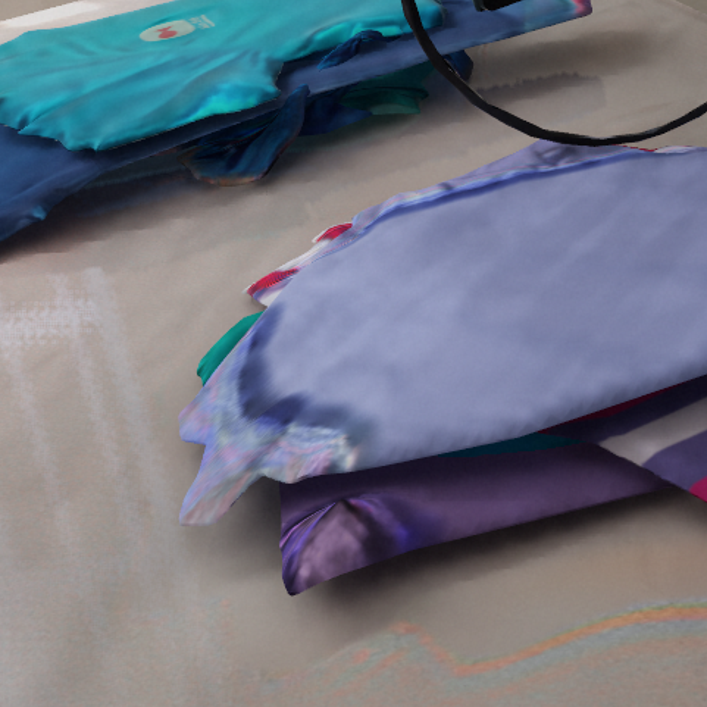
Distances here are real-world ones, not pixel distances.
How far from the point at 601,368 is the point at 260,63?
53.5cm

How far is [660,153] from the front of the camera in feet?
3.049

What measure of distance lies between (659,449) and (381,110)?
541 millimetres

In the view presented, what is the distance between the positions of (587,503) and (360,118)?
0.541m

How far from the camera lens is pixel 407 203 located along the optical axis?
94.1 cm

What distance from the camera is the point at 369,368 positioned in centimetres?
78.4

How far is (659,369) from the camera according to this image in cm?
72.6

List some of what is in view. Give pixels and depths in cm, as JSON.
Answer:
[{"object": "turquoise shirt", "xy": [296, 16], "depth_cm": 129.8}, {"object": "lilac shirt", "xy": [700, 275], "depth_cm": 79.0}]

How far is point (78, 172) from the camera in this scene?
1135 mm

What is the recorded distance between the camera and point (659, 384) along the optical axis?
0.720 meters

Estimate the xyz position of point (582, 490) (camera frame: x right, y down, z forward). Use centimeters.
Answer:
(8.5, 5.1, 70.2)

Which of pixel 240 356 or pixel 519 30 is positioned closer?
pixel 240 356

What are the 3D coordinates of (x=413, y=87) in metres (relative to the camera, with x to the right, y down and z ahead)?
(0.039, -0.174, 1.237)

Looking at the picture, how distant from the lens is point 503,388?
74.0 centimetres

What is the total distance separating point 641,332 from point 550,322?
4.2 cm

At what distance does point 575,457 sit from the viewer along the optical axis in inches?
28.60

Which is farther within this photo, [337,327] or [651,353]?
[337,327]

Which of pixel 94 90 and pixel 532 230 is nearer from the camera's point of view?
pixel 532 230
